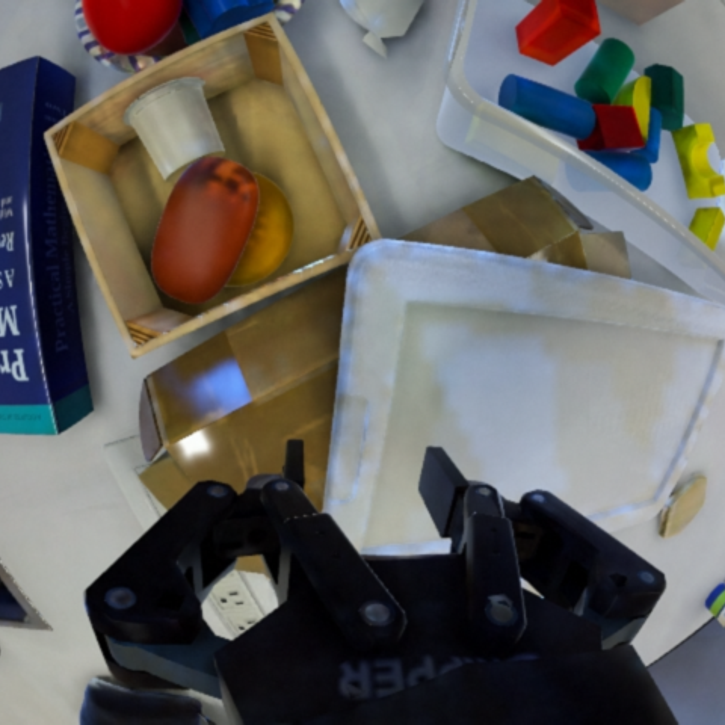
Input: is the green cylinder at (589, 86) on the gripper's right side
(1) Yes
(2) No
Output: 1
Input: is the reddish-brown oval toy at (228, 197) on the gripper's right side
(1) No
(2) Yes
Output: 1
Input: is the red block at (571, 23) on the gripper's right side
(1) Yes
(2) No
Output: 1
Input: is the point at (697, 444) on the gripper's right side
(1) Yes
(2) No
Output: 1
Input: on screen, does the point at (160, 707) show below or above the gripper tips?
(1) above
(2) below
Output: 2
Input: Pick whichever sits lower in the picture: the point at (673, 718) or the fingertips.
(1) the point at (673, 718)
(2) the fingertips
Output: 1
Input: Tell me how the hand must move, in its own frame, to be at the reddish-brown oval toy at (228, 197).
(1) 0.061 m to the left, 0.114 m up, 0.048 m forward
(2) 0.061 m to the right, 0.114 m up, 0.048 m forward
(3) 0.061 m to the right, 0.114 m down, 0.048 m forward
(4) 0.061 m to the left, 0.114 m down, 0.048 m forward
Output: 1
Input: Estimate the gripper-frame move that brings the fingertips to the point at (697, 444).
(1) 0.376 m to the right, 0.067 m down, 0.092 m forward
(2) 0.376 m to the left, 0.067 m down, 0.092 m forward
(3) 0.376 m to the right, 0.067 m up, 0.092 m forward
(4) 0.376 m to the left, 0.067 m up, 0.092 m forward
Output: 1
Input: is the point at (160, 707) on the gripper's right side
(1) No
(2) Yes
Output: 1
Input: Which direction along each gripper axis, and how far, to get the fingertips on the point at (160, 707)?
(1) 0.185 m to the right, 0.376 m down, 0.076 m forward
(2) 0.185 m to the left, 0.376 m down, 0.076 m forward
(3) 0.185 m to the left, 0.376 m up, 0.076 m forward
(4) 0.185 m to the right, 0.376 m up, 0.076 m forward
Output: 2
